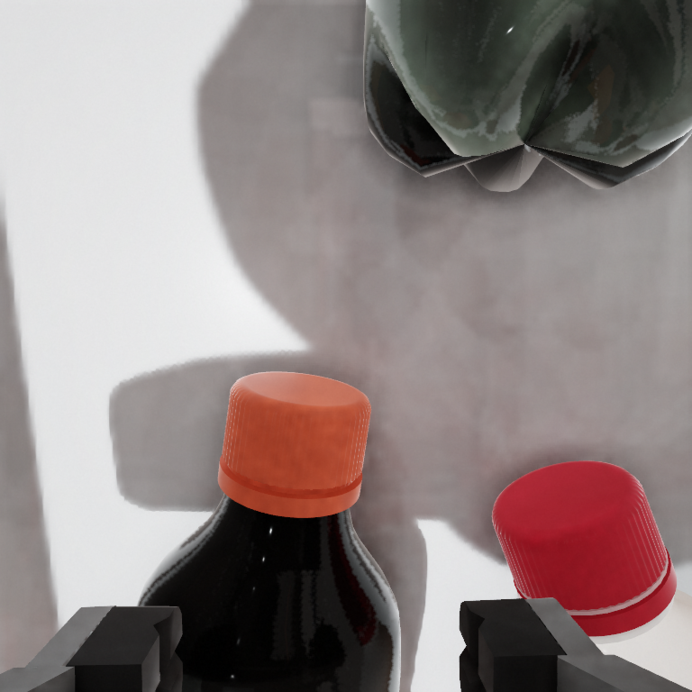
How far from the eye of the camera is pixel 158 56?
130mm

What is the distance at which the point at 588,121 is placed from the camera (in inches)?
3.07

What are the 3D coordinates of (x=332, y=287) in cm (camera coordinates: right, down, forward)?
(-0.4, -1.5, 13.6)

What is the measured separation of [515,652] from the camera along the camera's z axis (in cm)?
6.7

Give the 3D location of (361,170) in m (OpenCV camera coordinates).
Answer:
(0.004, -0.044, 0.131)

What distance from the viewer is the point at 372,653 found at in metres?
0.100

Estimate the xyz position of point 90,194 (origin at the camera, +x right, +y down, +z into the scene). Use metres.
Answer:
(-0.068, -0.040, 0.136)

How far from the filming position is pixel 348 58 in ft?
0.416

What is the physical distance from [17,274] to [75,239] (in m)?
0.020

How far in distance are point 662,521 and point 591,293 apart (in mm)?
66

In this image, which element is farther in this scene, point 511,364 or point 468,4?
point 511,364

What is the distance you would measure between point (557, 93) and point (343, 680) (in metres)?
0.107

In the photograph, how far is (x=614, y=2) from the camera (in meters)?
0.066

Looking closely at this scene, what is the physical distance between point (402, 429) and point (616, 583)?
0.201 ft

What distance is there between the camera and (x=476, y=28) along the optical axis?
69 millimetres

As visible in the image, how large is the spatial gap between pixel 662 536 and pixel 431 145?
12.2 centimetres

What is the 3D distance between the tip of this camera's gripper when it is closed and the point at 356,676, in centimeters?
1.8

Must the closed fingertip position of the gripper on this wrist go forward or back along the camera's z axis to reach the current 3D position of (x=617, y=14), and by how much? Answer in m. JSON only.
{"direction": "back", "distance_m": 0.018}

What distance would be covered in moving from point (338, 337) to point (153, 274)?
52mm

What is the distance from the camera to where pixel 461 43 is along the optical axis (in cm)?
7.1

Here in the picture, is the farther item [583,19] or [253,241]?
[253,241]

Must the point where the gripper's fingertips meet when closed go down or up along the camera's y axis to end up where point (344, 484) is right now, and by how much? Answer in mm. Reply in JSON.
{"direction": "up", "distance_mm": 21}

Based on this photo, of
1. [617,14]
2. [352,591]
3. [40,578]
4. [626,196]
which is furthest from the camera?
[40,578]

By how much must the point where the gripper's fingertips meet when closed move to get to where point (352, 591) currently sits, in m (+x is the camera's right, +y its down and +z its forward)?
(0.005, 0.001, 0.019)

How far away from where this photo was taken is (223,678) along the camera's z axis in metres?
0.089

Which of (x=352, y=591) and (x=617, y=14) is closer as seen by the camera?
(x=617, y=14)

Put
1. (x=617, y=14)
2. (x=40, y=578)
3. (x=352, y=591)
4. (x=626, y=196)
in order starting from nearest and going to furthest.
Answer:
(x=617, y=14) < (x=352, y=591) < (x=626, y=196) < (x=40, y=578)
